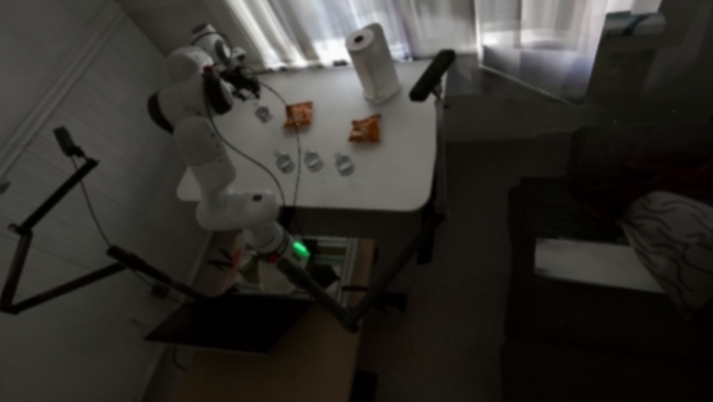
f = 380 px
- From the camera, how far is the white paper towel roll @ (367, 40)? Reply in plain English.
- In camera coordinates, the white paper towel roll @ (367, 40) has a depth of 148 cm.
- How much more distant from the viewpoint is point (498, 258) than the water bottle @ (346, 171)? Reply in plain English.
- Relative to the camera, point (498, 258) is deeper than the water bottle @ (346, 171) by 53 cm.
- What distance is point (453, 198) from the camera at? Reply in plain English.
- From the viewpoint of this photo, point (453, 198) is 218 cm away.
